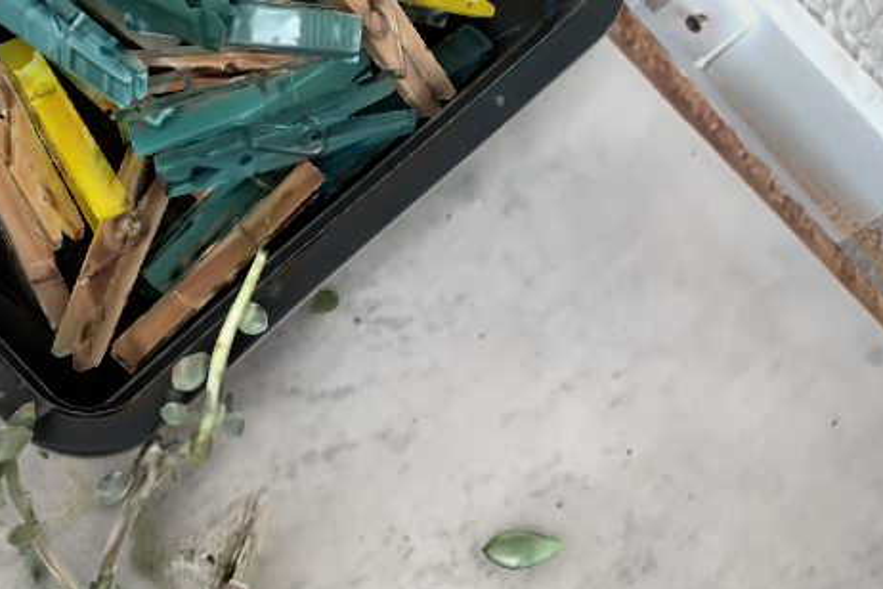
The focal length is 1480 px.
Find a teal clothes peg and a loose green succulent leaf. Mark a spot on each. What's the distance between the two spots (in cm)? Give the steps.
Teal clothes peg: pixel (239, 148), depth ≈ 43.4 cm
Loose green succulent leaf: pixel (520, 544), depth ≈ 45.9 cm
Gap across the image ≈ 14.5 cm
Depth gap = 45.9 - 43.4 = 2.5 cm
Total distance = √(gap across the image² + depth gap²) = √(14.5² + 2.5²) = 14.7 cm
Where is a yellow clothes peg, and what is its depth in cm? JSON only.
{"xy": [96, 199], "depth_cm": 42.4}
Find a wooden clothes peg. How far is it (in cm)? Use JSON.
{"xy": [23, 163], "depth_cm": 43.8}
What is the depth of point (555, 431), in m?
0.472
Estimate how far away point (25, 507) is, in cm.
36.9
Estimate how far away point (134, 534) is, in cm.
43.8
